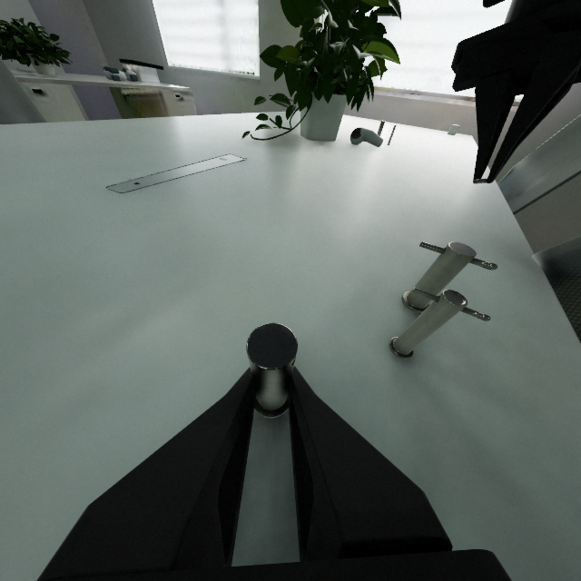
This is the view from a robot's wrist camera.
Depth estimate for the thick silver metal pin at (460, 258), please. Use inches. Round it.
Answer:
Approximately 5 in.
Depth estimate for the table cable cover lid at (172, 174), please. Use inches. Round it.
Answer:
Approximately 14 in.
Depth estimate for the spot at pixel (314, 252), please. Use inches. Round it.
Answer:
Approximately 9 in.
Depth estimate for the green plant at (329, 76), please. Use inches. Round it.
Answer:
Approximately 21 in.
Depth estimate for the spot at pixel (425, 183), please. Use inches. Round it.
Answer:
Approximately 18 in.
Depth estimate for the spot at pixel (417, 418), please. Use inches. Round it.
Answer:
Approximately 5 in.
